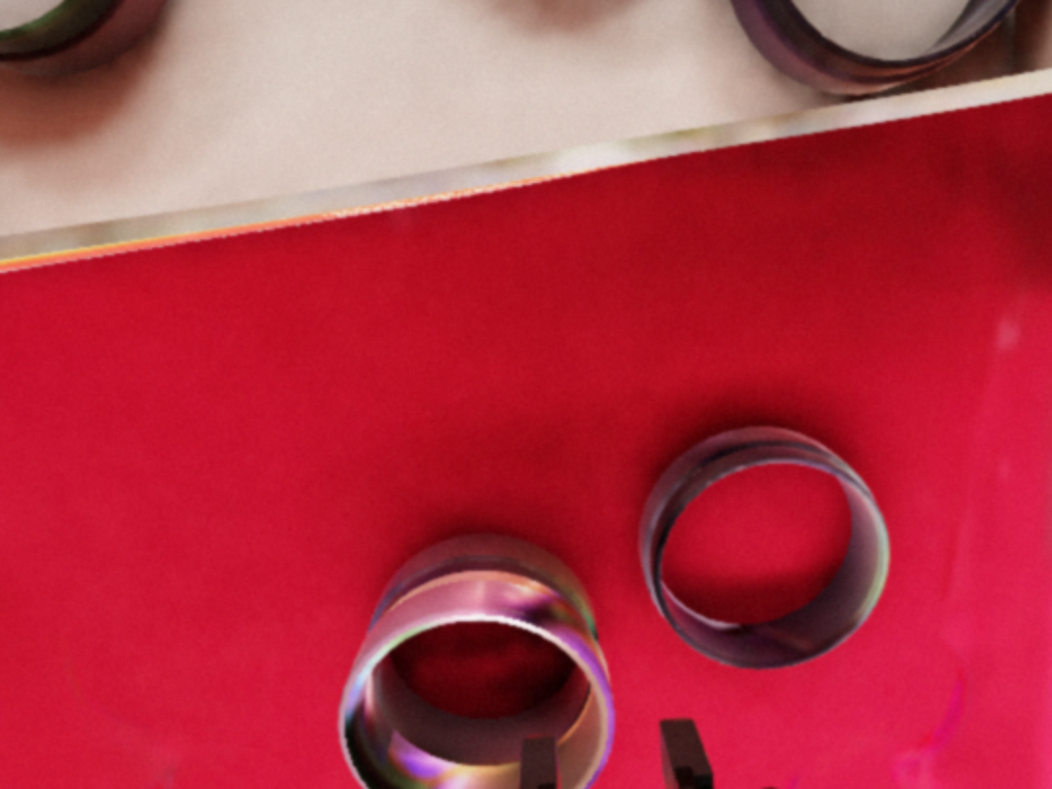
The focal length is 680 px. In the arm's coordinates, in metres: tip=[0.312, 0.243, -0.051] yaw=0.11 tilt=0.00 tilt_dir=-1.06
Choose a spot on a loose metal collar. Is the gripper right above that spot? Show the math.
Loose metal collar: pixel (373, 751)
Where the gripper would land: (603, 711)
Error right in the image ≈ -0.065 m
Error up in the image ≈ -0.011 m
Image right, in the arm's axes = (cos(yaw), sin(yaw)) = (cos(0.11), sin(0.11)) = (0.994, 0.110)
Image up, in the arm's axes = (-sin(yaw), cos(yaw)) = (-0.110, 0.994)
Move = error right * image right + error up * image up = -0.065 * (0.994, 0.110) + (-0.011) * (-0.110, 0.994) = (-0.063, -0.018) m
Target = tip + move = (0.312, 0.243) + (-0.063, -0.018) = (0.249, 0.225) m
Length of the move = sqrt((-0.063)^2 + (-0.018)^2) = 0.066 m
Lined up (within 0.02 m)? 0.066 >= 0.02, so no
